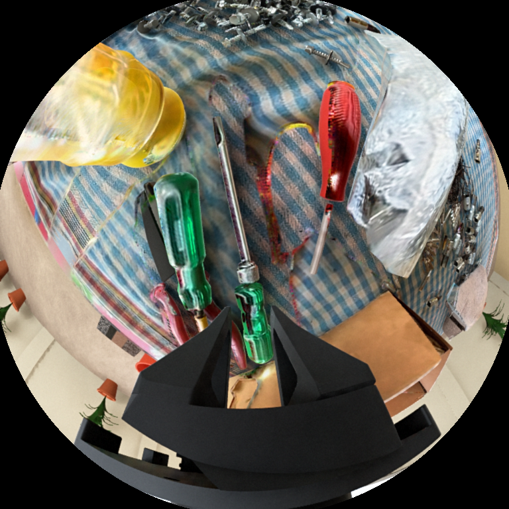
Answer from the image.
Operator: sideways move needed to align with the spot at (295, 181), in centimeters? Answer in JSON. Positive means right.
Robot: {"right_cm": 2.8}
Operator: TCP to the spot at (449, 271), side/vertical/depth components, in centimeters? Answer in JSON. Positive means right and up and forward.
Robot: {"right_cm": 26.2, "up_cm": 0.5, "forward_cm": 1.8}
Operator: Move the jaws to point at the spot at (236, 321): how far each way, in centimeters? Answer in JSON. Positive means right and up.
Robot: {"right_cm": -1.2, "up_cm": -2.8}
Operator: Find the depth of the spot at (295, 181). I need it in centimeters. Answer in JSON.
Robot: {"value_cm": 10.2}
